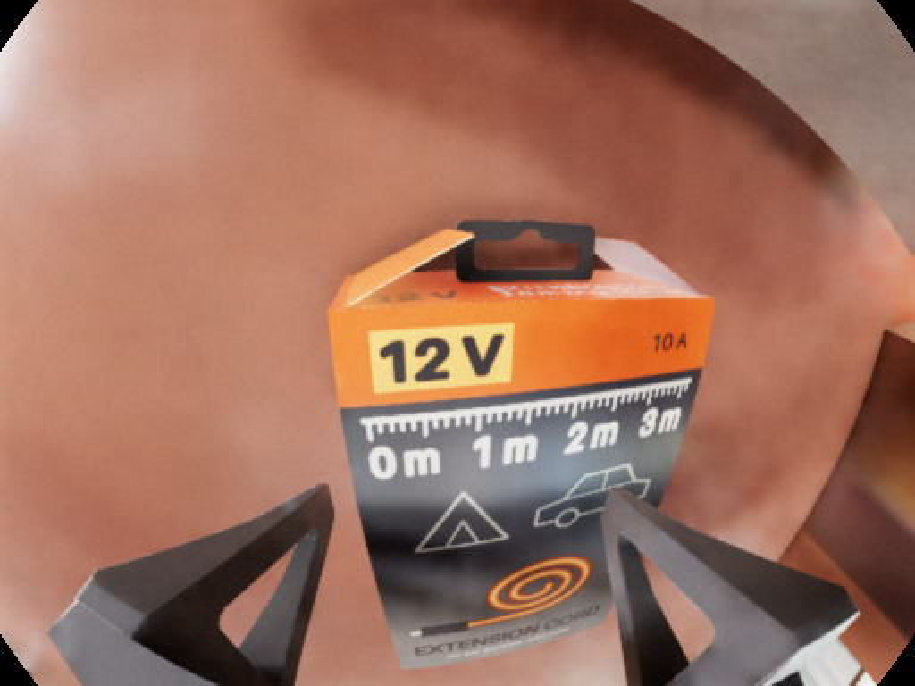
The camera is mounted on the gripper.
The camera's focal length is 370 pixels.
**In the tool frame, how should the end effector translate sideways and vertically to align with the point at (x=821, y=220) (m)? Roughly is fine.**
Go 0.24 m right and 0.11 m up.

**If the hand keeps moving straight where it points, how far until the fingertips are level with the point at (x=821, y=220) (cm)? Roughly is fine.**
I'd say 11 cm.

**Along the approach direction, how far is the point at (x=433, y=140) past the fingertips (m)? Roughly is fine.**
0.04 m more.

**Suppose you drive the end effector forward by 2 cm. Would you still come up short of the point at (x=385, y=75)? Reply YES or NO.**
YES

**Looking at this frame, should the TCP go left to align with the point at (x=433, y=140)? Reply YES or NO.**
YES

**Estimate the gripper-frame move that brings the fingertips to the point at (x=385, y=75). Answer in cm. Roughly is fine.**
It's 3 cm left, 13 cm up and 4 cm forward in the gripper's frame.

